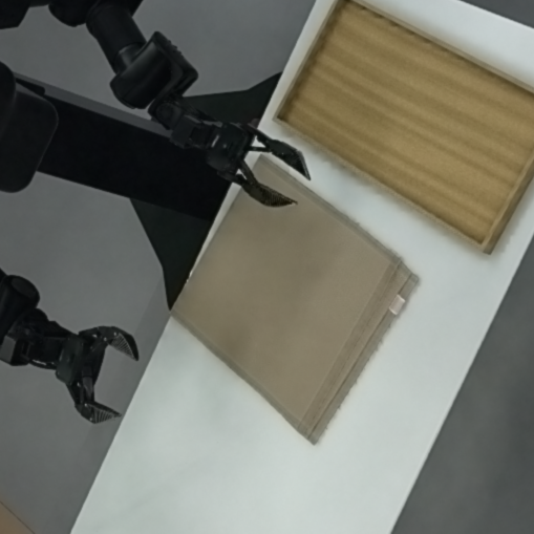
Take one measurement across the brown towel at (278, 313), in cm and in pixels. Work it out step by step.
True size ≈ 33.7 cm
Opposite edges: (239, 375), (342, 213)
Size in pixels = √((342 − 239)² + (375 − 213)²) = 192 px
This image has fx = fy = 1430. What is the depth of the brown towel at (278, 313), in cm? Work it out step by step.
Depth = focal length × true size ÷ size in pixels = 1430 × 33.7 ÷ 192 = 251.0 cm
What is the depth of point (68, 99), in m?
2.85
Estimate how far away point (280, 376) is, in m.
2.41
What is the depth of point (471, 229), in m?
2.24
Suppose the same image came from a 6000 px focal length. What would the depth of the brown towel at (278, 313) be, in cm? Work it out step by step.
Depth = focal length × true size ÷ size in pixels = 6000 × 33.7 ÷ 192 = 1053.1 cm
